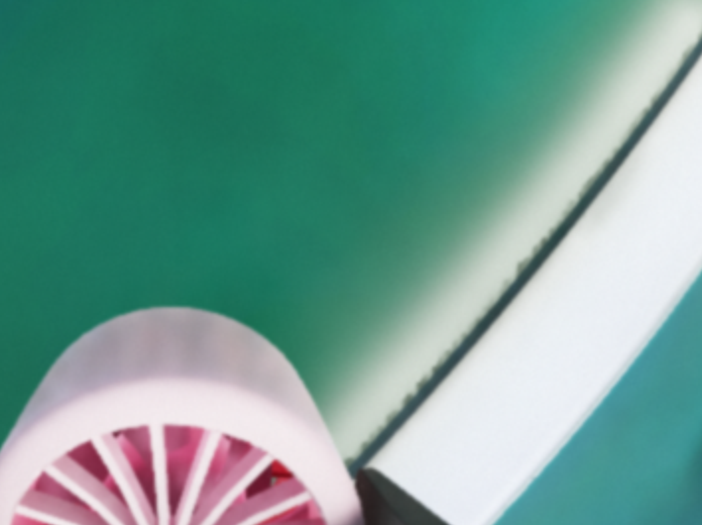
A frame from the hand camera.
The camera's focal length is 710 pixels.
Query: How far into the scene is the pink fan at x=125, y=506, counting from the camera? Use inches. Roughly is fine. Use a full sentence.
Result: In this image, the depth of the pink fan at x=125, y=506 is roughly 4in.
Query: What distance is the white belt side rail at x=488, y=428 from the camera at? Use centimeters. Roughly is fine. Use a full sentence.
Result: Along the camera's viewing axis, the white belt side rail at x=488, y=428 is 26cm out.
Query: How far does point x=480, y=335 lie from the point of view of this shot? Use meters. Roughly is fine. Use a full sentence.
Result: The estimated depth of point x=480, y=335 from the camera is 0.26m.
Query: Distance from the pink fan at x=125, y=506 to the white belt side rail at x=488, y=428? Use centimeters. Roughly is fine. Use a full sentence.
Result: The straight-line distance between the white belt side rail at x=488, y=428 and the pink fan at x=125, y=506 is 19cm.
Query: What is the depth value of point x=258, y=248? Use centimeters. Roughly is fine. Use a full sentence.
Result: Relative to the camera, point x=258, y=248 sits at a depth of 26cm.
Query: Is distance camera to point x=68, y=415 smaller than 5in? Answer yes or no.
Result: yes
